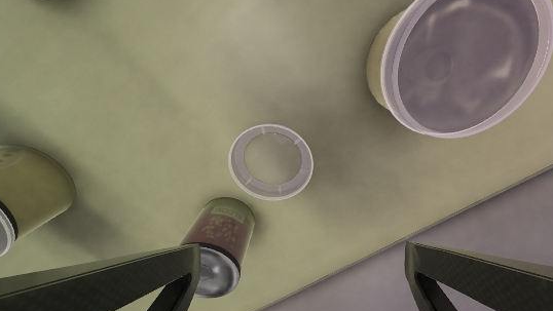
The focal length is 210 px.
How far sideways, vertically and forward or back is the cylindrical container @ (37,179) from the tool tip, in millimeters? Count right and up and forward as positive. -224, +15, +94
What tool-frame translation puts the tip on the spot at pixel (105,78), in millimeters? Use signs: + is right and up and forward. -157, +96, +88
Quick sanity check: is the spot at pixel (469,243) closer than 100 mm to the end effector tips? nope
Alignment to the spot at pixel (245,279), two components please: lateral and vertical. Give it in millimeters. Use signs: + is right and up. -72, -123
Please estimate how far the spot at pixel (245,279) lies ahead of the gripper tips along its pointing axis. Give it in millimeters. 165
